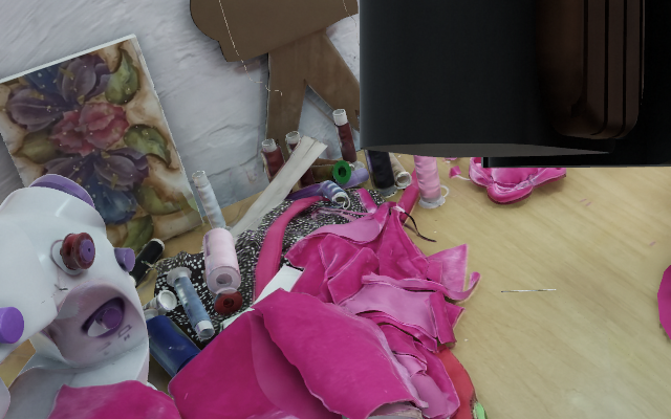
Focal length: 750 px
The estimated depth of the curved pink strip @ 265,257 from the camera is 56.5cm.
In camera coordinates, the point at 135,56 has a depth of 64.4cm.
The depth of the point at 179,235 is 69.1cm.
From where the picture was taken, the green ended spool @ 336,173 is about 67.4cm away.
In this image, the depth of the pale pink thread spool @ 219,277 is roughly 53.2cm.
The depth at the point at 345,139 is 70.0cm.
The distance from the green ended spool @ 336,173 to the point at 631,230 is 25.4cm.
From the camera's viewpoint, the closer of the point at 211,199 and the point at 126,324 is the point at 126,324.
